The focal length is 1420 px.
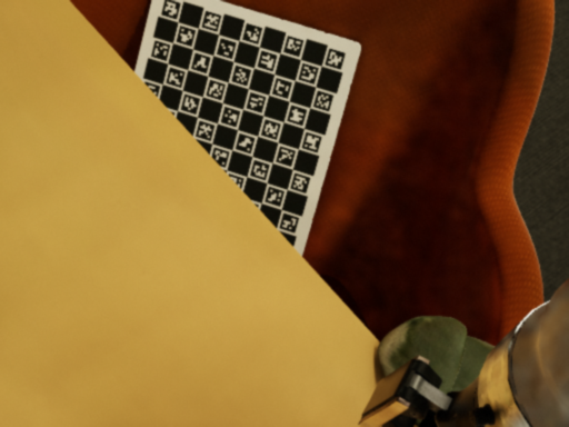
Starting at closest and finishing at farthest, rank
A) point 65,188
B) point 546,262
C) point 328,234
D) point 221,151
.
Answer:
point 65,188, point 221,151, point 328,234, point 546,262

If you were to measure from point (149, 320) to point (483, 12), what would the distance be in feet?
1.305

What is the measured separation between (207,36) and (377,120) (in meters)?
0.176

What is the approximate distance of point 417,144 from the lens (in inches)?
51.30

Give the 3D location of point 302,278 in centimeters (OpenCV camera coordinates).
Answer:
(1.4, 4.9, 106.4)

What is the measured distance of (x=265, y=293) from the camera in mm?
1055

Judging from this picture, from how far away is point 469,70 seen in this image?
1226 mm

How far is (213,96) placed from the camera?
1.314 metres

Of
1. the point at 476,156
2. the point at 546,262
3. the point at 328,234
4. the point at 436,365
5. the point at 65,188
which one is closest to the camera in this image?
the point at 436,365

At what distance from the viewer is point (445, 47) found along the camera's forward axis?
4.072 feet

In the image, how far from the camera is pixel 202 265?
1.063m

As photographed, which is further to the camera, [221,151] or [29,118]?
[221,151]

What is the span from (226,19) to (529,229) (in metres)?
0.803

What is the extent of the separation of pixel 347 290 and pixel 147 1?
37.8 centimetres

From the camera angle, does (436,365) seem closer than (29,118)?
Yes

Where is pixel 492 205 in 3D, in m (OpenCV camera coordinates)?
(0.175, -0.007, 1.191)

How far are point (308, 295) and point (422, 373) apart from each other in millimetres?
240

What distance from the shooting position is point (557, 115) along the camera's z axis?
2066 millimetres

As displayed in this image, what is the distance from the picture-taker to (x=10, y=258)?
105.4cm

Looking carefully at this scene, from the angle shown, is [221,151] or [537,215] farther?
[537,215]

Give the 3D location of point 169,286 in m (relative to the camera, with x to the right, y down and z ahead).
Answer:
(-0.085, 0.054, 1.052)

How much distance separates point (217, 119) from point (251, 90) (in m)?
0.043

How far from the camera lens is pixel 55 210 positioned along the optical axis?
1077 millimetres
